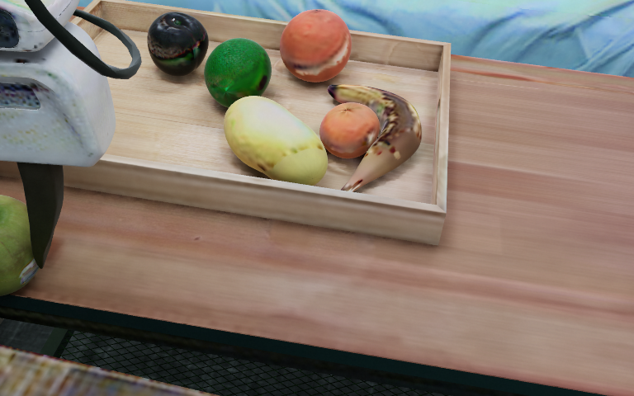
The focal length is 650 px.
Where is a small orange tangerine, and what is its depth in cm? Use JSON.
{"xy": [347, 130], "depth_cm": 57.3}
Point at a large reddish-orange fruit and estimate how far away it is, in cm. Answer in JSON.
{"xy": [311, 44], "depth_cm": 65.4}
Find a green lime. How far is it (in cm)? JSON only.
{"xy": [246, 59], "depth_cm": 61.3}
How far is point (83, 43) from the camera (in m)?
0.360
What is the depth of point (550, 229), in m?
0.549
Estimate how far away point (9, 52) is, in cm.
33.1
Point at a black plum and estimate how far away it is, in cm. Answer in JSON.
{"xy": [188, 45], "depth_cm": 66.1}
